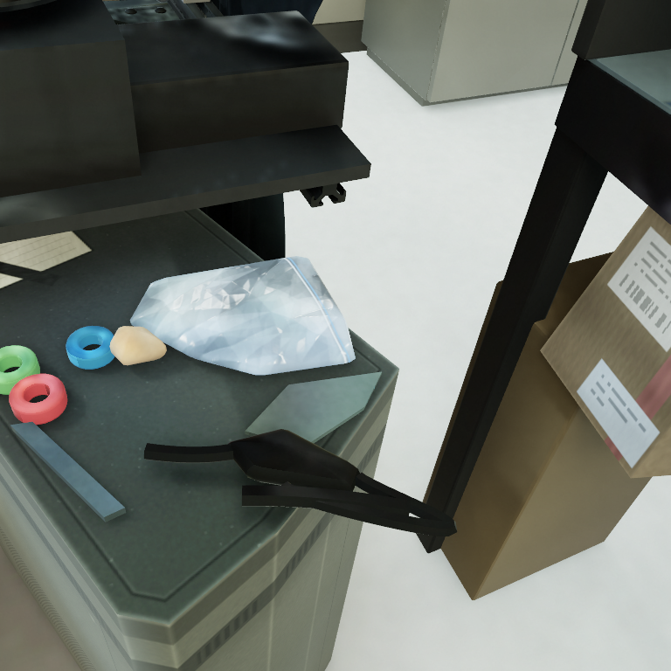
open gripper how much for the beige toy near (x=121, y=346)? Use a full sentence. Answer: For the beige toy near (x=121, y=346), the width is 3.4 cm.
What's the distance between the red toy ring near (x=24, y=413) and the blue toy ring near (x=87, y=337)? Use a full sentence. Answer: The distance of the red toy ring near (x=24, y=413) from the blue toy ring near (x=87, y=337) is about 7.6 cm.
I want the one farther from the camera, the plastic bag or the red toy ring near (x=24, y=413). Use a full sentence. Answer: Of the plastic bag and the red toy ring near (x=24, y=413), the camera is farther from the plastic bag.
